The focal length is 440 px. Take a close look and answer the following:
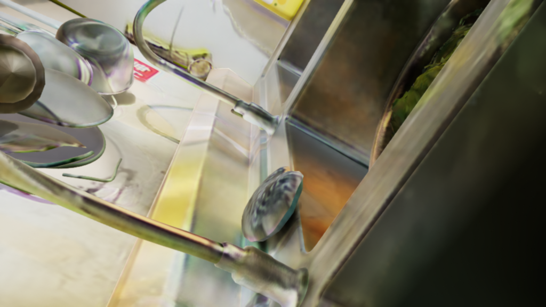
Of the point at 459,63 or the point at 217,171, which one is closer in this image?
the point at 459,63

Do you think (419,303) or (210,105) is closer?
(419,303)

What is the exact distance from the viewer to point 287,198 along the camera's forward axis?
1.478 ft

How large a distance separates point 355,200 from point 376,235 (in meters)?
0.040

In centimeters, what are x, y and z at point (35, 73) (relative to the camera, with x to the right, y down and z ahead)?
(-7.1, -2.4, 13.1)

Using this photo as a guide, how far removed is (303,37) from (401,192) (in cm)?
88.6

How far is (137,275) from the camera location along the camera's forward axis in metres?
0.438

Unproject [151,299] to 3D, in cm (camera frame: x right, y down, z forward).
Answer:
(-11.2, 13.6, 40.7)

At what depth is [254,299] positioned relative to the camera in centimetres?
44.1

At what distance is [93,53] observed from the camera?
77.6 cm

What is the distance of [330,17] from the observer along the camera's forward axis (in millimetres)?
1117

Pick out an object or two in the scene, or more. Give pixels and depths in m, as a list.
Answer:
- silvery kitchen utensil (84,108): 0.542 m
- sink tap spout (97,206): 0.333 m

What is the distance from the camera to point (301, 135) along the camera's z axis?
2.349ft

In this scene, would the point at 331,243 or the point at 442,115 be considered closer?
the point at 442,115

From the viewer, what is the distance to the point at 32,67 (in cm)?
12.8

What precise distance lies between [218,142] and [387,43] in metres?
0.329

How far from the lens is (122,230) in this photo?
0.340 m

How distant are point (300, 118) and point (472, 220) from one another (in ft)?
1.472
